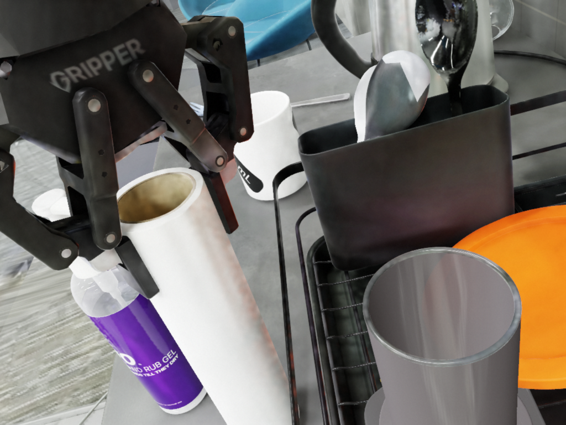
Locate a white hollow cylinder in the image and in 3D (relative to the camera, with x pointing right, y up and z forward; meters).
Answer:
(162, 221), at (-0.054, -0.004, 0.218)

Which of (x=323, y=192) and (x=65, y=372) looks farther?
(x=65, y=372)

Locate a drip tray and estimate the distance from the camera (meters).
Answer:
[309,264], 0.424 meters

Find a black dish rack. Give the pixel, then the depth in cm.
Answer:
(292, 380), 25.4 cm

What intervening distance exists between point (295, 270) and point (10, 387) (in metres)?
1.61

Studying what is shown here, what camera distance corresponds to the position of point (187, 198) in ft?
0.75

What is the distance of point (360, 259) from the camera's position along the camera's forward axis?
397 millimetres

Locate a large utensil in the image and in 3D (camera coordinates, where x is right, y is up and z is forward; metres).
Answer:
(403, 68), at (0.083, 0.099, 0.336)

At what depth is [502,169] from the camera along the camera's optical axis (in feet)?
1.18

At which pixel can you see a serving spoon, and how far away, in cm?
[439, 31], 37.8 cm

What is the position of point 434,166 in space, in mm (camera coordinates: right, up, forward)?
(111, 34, 357)

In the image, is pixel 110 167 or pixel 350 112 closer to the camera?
pixel 110 167

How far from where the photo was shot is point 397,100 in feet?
1.13

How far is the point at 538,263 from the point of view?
1.076 ft

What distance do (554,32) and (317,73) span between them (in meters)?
0.36

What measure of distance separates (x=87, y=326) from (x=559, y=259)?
5.859 ft

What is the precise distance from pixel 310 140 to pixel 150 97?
0.22 m

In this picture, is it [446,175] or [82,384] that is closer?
[446,175]

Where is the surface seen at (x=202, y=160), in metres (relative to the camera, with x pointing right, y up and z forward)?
(-0.039, 0.025, 0.233)

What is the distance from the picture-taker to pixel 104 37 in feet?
0.60

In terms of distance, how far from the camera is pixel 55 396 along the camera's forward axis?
1.59m

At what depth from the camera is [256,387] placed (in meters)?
0.30
